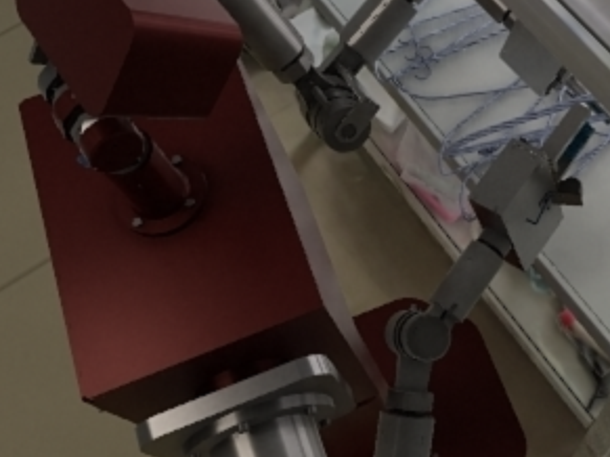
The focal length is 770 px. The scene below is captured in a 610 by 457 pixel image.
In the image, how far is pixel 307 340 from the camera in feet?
1.974

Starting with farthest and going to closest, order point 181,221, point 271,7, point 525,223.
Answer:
point 271,7 → point 525,223 → point 181,221

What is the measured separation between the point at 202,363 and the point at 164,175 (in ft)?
0.445

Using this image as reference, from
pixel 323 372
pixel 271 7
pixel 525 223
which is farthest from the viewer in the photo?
pixel 271 7

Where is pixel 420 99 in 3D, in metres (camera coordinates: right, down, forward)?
(0.170, -0.192, 1.147)

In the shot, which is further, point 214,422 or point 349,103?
point 349,103

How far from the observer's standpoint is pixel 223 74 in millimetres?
472

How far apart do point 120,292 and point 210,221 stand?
0.080 metres

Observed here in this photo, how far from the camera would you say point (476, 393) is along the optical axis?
61.44 inches

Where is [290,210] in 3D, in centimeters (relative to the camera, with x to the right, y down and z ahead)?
(-1.0, -1.3, 59.1)

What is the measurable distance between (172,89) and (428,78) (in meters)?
0.759

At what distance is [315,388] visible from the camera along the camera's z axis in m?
0.583

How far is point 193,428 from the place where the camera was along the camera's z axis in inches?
22.43

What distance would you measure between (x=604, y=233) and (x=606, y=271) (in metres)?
0.055

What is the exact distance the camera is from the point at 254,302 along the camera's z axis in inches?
22.29

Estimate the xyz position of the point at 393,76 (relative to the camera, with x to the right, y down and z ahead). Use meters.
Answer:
(0.130, -0.226, 1.158)

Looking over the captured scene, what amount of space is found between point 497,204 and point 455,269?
0.088 m

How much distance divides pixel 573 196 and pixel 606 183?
0.868 ft

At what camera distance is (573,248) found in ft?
3.274

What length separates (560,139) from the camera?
81.9 cm

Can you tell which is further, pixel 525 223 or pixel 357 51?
pixel 357 51

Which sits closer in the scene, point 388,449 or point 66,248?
point 66,248

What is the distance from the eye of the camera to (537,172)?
0.770 m
